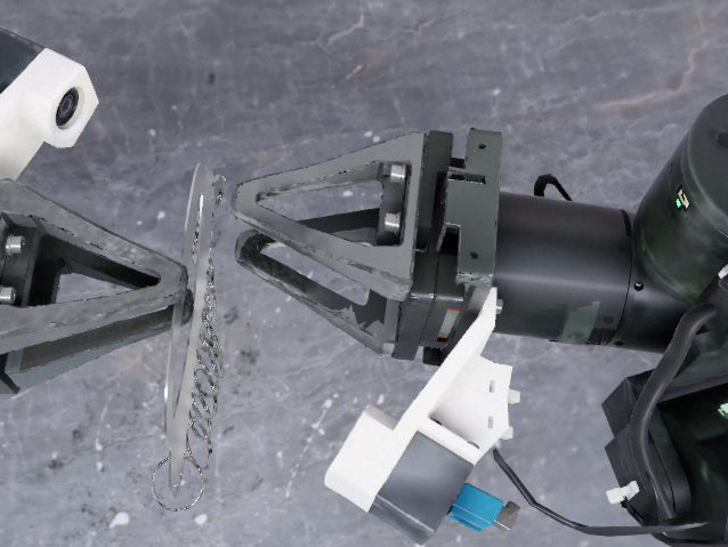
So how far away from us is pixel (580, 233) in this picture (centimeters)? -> 39 centimetres
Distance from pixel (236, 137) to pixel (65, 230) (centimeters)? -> 39 centimetres
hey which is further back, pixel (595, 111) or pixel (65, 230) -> Pixel (595, 111)
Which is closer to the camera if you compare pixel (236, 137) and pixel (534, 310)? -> Pixel (534, 310)
